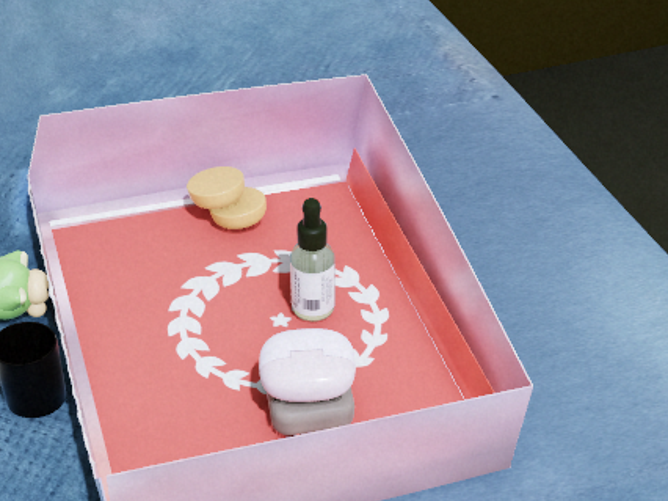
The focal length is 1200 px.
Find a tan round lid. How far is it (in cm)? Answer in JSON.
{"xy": [201, 189], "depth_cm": 80.0}
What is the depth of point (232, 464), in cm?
59.7
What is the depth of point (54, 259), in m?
0.787
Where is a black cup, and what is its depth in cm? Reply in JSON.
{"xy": [29, 344], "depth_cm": 69.4}
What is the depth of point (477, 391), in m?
0.700
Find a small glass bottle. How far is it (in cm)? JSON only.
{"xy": [319, 297], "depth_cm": 73.9}
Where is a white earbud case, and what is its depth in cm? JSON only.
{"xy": [287, 376], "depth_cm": 66.4}
